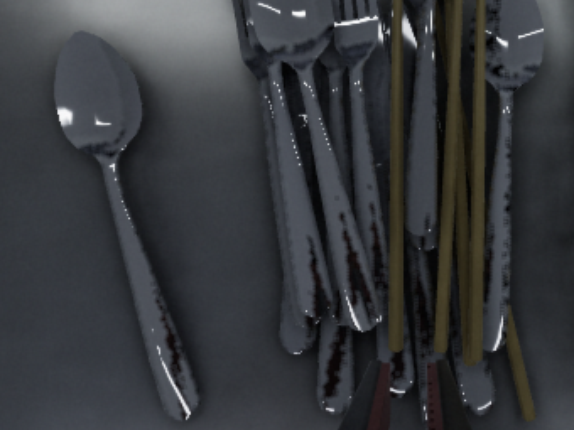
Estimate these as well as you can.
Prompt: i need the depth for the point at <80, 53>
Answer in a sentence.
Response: It's about 23.3 centimetres away.

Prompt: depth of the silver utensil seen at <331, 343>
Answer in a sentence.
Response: I'd say 19.2 centimetres.

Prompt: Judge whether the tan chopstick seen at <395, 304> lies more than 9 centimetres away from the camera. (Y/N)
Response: Y

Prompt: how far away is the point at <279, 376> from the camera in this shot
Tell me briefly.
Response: Maybe 20.6 centimetres.

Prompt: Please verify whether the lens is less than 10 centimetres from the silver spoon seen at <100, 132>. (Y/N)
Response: N

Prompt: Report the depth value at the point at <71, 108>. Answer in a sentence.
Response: I'd say 23.5 centimetres.

